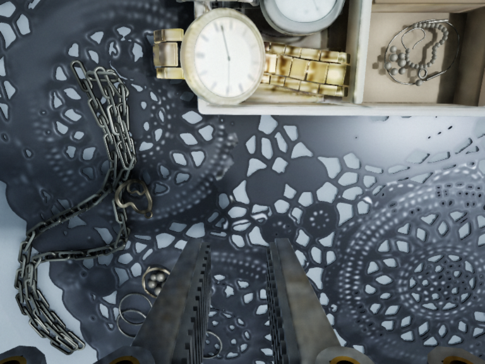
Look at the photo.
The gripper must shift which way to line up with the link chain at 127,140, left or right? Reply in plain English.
With respect to the fingers, the link chain is located on the left.
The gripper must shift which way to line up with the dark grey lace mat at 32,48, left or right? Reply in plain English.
With respect to the fingers, the dark grey lace mat at 32,48 is located on the left.
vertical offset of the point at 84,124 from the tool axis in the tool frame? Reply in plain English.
In the gripper frame, the vertical correction needed to align with the point at 84,124 is 0.044 m up.
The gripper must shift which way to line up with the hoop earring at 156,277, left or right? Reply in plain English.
With respect to the fingers, the hoop earring at 156,277 is located on the left.
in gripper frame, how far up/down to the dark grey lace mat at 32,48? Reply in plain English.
The up/down offset of the dark grey lace mat at 32,48 from the tool axis, in the gripper's own frame, is 0.081 m up.
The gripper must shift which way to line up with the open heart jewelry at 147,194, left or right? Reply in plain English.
With respect to the fingers, the open heart jewelry at 147,194 is located on the left.
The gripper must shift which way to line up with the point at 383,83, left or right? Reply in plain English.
With respect to the fingers, the point at 383,83 is located on the right.
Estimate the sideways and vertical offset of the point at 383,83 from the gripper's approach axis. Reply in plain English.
The in-plane displacement from the gripper axis to the point at 383,83 amounts to 0.066 m right and 0.065 m up.
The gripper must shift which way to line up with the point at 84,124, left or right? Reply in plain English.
With respect to the fingers, the point at 84,124 is located on the left.
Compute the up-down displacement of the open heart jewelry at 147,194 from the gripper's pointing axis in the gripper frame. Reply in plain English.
In the gripper frame, the open heart jewelry at 147,194's up/down displacement from the approach line is 0.008 m up.
